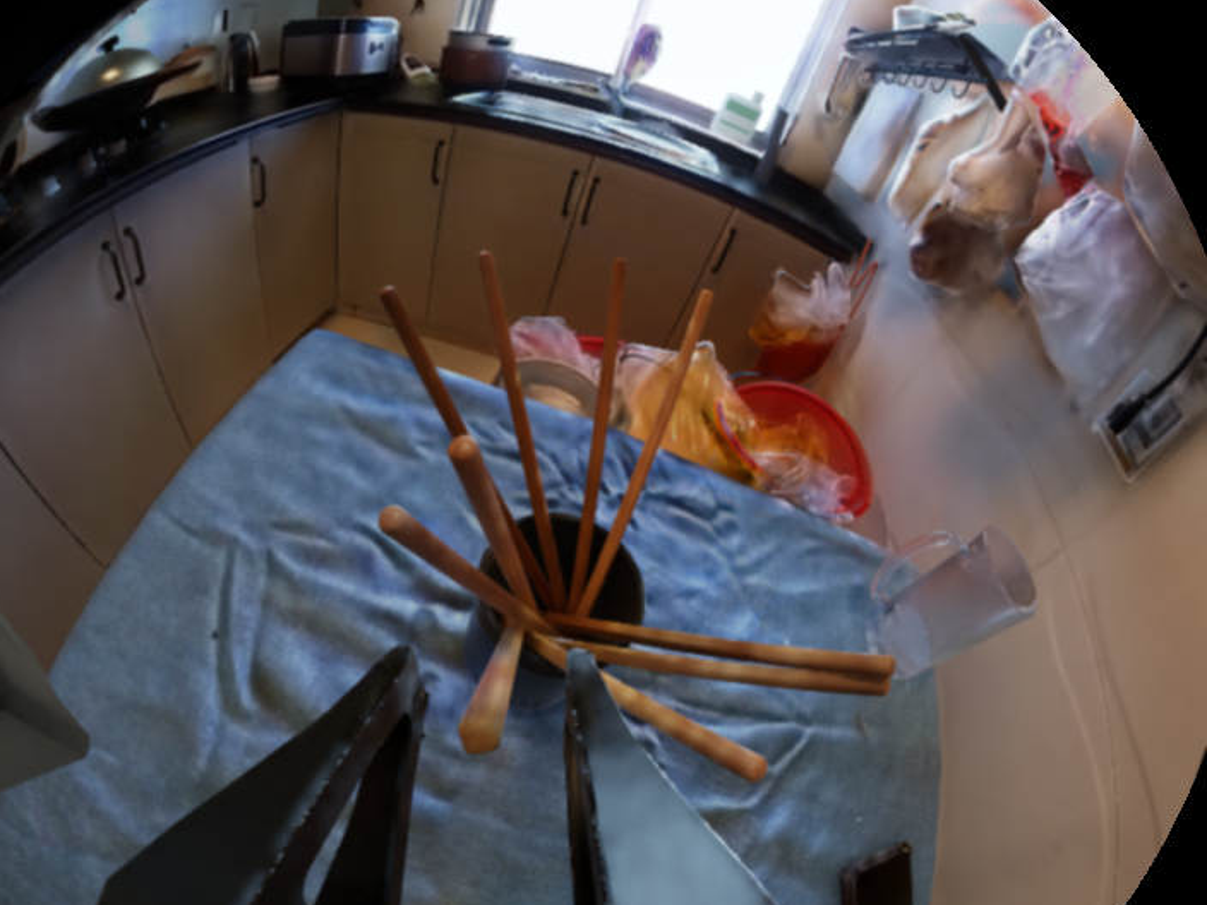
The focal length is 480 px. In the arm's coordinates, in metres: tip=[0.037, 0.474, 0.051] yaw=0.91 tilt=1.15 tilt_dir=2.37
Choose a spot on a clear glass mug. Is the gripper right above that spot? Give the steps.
Clear glass mug: at (942, 623)
Where the gripper would land: (486, 679)
Offset right in the image ~ 0.366 m
Offset up in the image ~ 0.062 m
Image right, in the arm's axes = (cos(yaw), sin(yaw)) = (cos(0.91), sin(0.91)) = (0.614, 0.790)
Image up, in the arm's axes = (-sin(yaw), cos(yaw)) = (-0.790, 0.614)
Move = offset right * image right + offset up * image up = 0.366 * (0.614, 0.790) + 0.062 * (-0.790, 0.614) = (0.176, 0.327) m
New position = tip + move = (0.037, 0.474) + (0.176, 0.327) = (0.213, 0.801) m
Length of the move = sqrt(0.176**2 + 0.327**2) = 0.371 m
Lined up (within 0.02 m)? 0.371 >= 0.02, so no
